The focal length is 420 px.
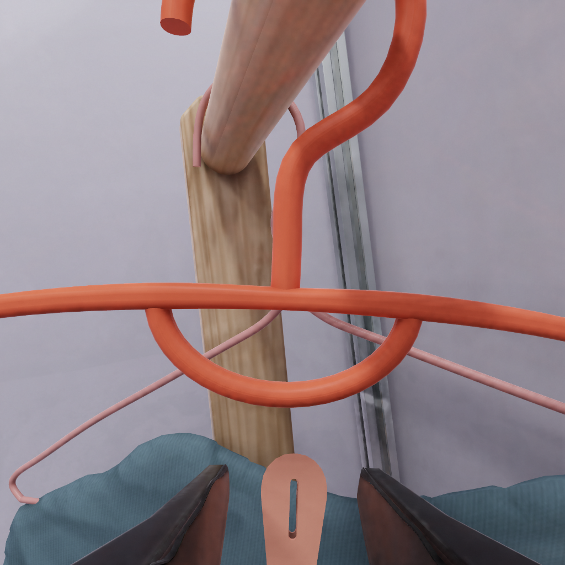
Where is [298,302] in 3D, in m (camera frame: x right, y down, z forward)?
(0.004, 0.004, 0.093)

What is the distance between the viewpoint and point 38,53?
0.407 metres

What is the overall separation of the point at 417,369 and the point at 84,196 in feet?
1.225

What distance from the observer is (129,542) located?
0.062 meters

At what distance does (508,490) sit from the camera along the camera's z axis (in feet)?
0.476

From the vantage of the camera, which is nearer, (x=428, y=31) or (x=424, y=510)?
(x=424, y=510)

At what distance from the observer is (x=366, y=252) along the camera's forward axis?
427mm

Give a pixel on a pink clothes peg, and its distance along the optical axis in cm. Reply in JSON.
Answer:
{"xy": [285, 540], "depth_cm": 10.5}

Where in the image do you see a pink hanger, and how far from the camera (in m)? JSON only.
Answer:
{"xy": [559, 408], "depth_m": 0.144}

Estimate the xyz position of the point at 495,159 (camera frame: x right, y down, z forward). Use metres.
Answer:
(0.142, -0.082, 0.278)

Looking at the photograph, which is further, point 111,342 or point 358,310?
point 111,342

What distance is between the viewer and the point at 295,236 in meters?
0.094

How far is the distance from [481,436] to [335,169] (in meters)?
0.271

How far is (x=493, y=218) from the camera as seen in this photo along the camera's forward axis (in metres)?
0.287

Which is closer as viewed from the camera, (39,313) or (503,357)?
(39,313)

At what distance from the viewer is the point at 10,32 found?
1.308 feet

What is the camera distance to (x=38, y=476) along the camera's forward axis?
1.350 ft

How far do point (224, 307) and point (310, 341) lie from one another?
0.386 m

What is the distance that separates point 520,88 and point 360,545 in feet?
0.871

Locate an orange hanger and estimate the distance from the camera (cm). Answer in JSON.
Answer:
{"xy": [496, 316], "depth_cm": 9.4}
